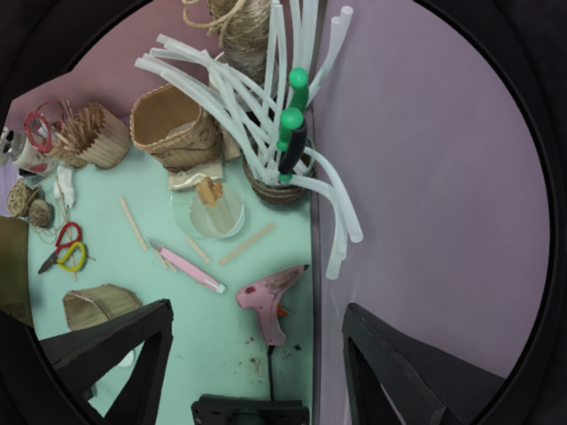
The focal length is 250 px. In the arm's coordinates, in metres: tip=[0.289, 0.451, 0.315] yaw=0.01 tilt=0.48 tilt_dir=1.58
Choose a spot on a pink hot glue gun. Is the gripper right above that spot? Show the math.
Pink hot glue gun: pixel (271, 289)
Where the gripper would land: (275, 263)
Error right in the picture: about -0.005 m
Error up in the picture: about -0.038 m
Picture right, in the arm's axes = (cos(yaw), sin(yaw)) = (cos(0.01), sin(0.01)) = (1.000, 0.010)
Picture up, in the arm's axes = (-sin(yaw), cos(yaw)) = (-0.010, 1.000)
Move = error right * picture right + error up * picture up = -0.005 * (1.000, 0.010) + (-0.038) * (-0.010, 1.000) = (-0.005, -0.038) m
Goal = tip + move = (0.289, 0.451) + (-0.005, -0.038) = (0.284, 0.413) m
Distance to move = sqrt((-0.005)^2 + (-0.038)^2) = 0.038 m
Lined up (within 0.02 m)? 0.038 >= 0.02, so no
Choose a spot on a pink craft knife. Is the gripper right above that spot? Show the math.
Pink craft knife: pixel (170, 254)
Where the gripper would land: (275, 263)
Error right in the picture: about -0.176 m
Error up in the picture: about 0.010 m
Picture right, in the arm's axes = (cos(yaw), sin(yaw)) = (cos(0.01), sin(0.01)) = (1.000, 0.010)
Picture up, in the arm's axes = (-sin(yaw), cos(yaw)) = (-0.010, 1.000)
Move = error right * picture right + error up * picture up = -0.176 * (1.000, 0.010) + 0.010 * (-0.010, 1.000) = (-0.176, 0.008) m
Goal = tip + move = (0.289, 0.451) + (-0.176, 0.008) = (0.113, 0.459) m
Distance to move = sqrt((-0.176)^2 + 0.008^2) = 0.176 m
Lined up (within 0.02 m)? 0.176 >= 0.02, so no
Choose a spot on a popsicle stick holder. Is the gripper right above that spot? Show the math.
Popsicle stick holder: pixel (112, 140)
Where the gripper would land: (275, 263)
Error right in the picture: about -0.295 m
Error up in the picture: about 0.206 m
Picture right, in the arm's axes = (cos(yaw), sin(yaw)) = (cos(0.01), sin(0.01)) = (1.000, 0.010)
Picture up, in the arm's axes = (-sin(yaw), cos(yaw)) = (-0.010, 1.000)
Move = error right * picture right + error up * picture up = -0.295 * (1.000, 0.010) + 0.206 * (-0.010, 1.000) = (-0.297, 0.203) m
Goal = tip + move = (0.289, 0.451) + (-0.297, 0.203) = (-0.008, 0.654) m
Distance to move = sqrt((-0.297)^2 + 0.203^2) = 0.360 m
Lined up (within 0.02 m)? 0.360 >= 0.02, so no
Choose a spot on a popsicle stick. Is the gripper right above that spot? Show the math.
Popsicle stick: pixel (137, 233)
Where the gripper would land: (275, 263)
Error right in the picture: about -0.250 m
Error up in the picture: about 0.043 m
Picture right, in the arm's axes = (cos(yaw), sin(yaw)) = (cos(0.01), sin(0.01)) = (1.000, 0.010)
Picture up, in the arm's axes = (-sin(yaw), cos(yaw)) = (-0.010, 1.000)
Move = error right * picture right + error up * picture up = -0.250 * (1.000, 0.010) + 0.043 * (-0.010, 1.000) = (-0.250, 0.040) m
Goal = tip + move = (0.289, 0.451) + (-0.250, 0.040) = (0.039, 0.491) m
Distance to move = sqrt((-0.250)^2 + 0.040^2) = 0.253 m
Lined up (within 0.02 m)? 0.253 >= 0.02, so no
